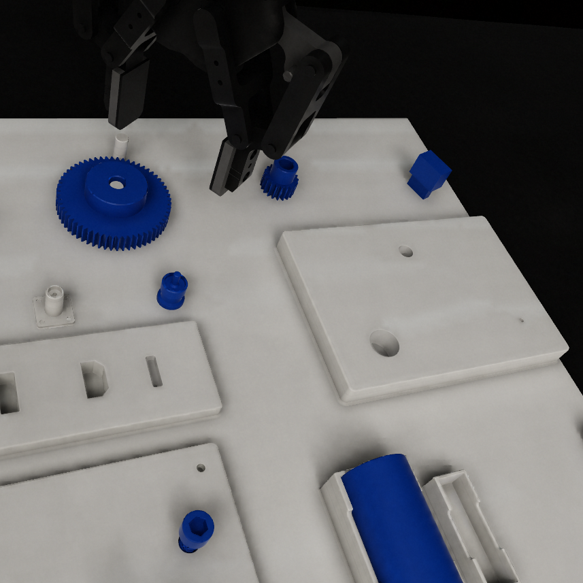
Assess if the small blue gear located at (x=282, y=179) is at a larger distance from the camera than the large blue cylinder located at (x=388, y=498). Write 1 for yes and 0 for no. 1
Can you estimate how far the surface at (x=339, y=496) is from the small blue gear located at (x=282, y=179)? roughly 197mm
Am I right that the surface at (x=168, y=328) is closer to the camera than the small blue bolt located at (x=191, y=529), or not? Write 1 for yes and 0 for no. 0
Measure the surface at (x=386, y=254) to the large blue cylinder located at (x=388, y=498), straight line. roughly 159mm
Let me check the distance from the surface at (x=168, y=328) to the small blue bolt located at (x=191, y=529). roughly 103mm
Which is the far one, the surface at (x=339, y=496) or the surface at (x=165, y=303)? the surface at (x=165, y=303)
In this picture, how far from the camera is the surface at (x=122, y=92)? roughly 348mm
